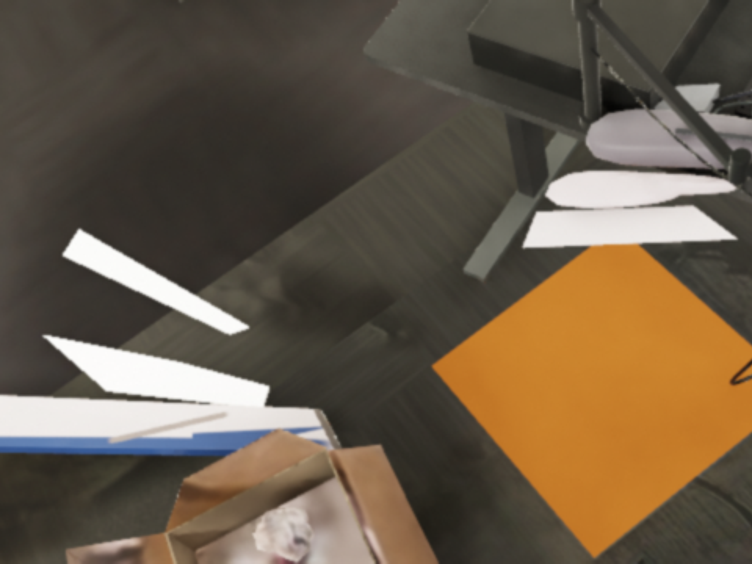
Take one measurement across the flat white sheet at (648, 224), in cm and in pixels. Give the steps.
True size ~ 29.4 cm
Opposite edges: (529, 229), (715, 222)
Apparent size = sqrt((715 - 529)**2 + (229 - 222)**2) = 186 px
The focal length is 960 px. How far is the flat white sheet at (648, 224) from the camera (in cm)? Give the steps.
Depth = focal length * true size / apparent size = 960 * 29.4 / 186 = 151.7 cm
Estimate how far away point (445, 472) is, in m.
2.283
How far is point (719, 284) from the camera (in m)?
2.355
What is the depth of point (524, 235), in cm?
255.4
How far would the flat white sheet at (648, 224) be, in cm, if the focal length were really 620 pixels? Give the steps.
Depth = focal length * true size / apparent size = 620 * 29.4 / 186 = 98.0 cm
